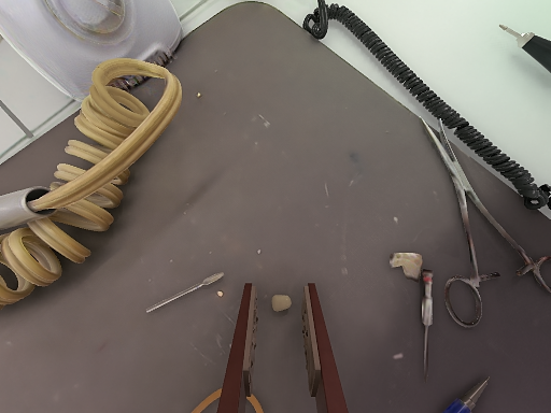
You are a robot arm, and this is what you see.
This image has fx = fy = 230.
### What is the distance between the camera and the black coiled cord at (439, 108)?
16.4 centimeters.

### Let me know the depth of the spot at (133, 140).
10.1 centimeters.

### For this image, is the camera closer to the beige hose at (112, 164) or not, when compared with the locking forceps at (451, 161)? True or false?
True.

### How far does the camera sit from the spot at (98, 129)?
13.4 centimeters.

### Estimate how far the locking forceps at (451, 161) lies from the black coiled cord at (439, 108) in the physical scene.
4.1 centimeters.

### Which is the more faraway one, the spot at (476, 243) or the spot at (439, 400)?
The spot at (476, 243).

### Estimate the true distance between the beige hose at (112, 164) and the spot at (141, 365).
11.1 centimeters.

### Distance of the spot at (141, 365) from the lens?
13.0 centimeters.

